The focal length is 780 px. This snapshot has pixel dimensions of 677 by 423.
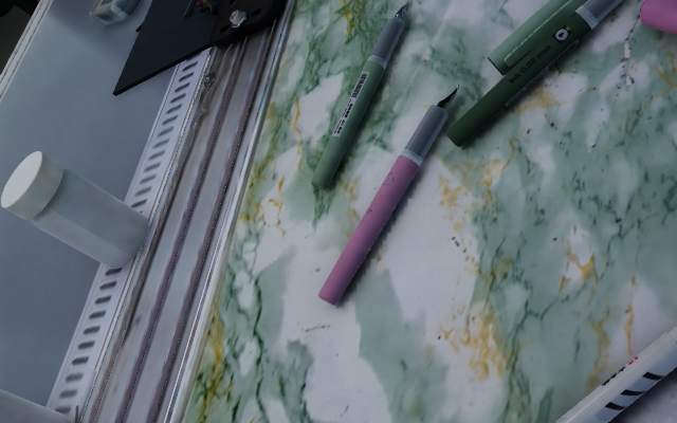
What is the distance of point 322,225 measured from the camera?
41.1 centimetres

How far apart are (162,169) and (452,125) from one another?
259mm

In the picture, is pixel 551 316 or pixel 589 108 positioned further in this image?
pixel 589 108

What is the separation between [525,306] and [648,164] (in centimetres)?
7.2

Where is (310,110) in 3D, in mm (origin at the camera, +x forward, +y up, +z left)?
(477, 62, 17)

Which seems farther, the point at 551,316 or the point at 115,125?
the point at 115,125

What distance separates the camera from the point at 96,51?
0.81m

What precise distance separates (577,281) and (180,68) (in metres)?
0.43

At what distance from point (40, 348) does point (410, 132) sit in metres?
0.32

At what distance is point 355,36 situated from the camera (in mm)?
486

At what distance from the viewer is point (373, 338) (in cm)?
34.5

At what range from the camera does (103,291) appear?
0.53 m

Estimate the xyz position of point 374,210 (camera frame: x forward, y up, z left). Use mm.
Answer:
(372, 0, -17)

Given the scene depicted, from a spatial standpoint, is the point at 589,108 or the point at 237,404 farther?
the point at 237,404

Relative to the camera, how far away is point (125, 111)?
670 millimetres

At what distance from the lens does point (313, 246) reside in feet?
1.33

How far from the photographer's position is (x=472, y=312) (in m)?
0.32
